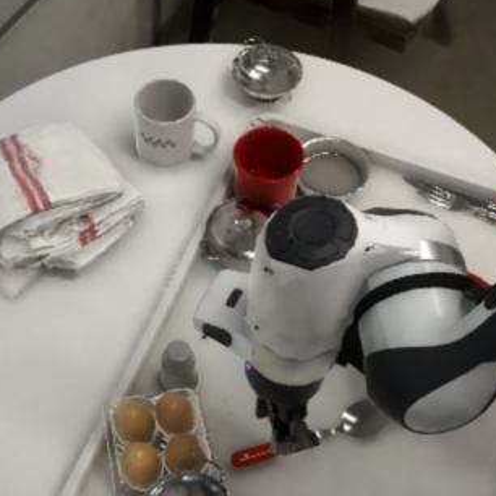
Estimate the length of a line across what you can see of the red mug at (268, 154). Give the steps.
Physical span ≈ 9.7 cm
Opposite edges: (258, 199), (275, 128)
Apparent span = √((275 - 258)² + (199 - 128)²) = 73 px
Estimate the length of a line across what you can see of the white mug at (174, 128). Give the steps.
Physical span ≈ 11.9 cm
Opposite edges: (157, 79), (186, 160)
Apparent span = √((186 - 157)² + (160 - 79)²) = 86 px
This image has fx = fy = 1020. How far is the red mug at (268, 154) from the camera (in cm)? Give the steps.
Distance = focal length · physical span / apparent span = 1020 · 9.7 / 73 = 135.5 cm
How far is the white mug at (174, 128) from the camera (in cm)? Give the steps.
Distance = focal length · physical span / apparent span = 1020 · 11.9 / 86 = 141.1 cm
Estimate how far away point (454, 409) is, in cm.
75.9
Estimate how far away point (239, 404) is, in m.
1.17
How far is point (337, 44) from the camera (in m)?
2.08
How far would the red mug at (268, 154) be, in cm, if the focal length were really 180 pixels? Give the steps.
Distance = focal length · physical span / apparent span = 180 · 9.7 / 73 = 23.9 cm
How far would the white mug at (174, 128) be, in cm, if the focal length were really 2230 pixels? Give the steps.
Distance = focal length · physical span / apparent span = 2230 · 11.9 / 86 = 308.6 cm
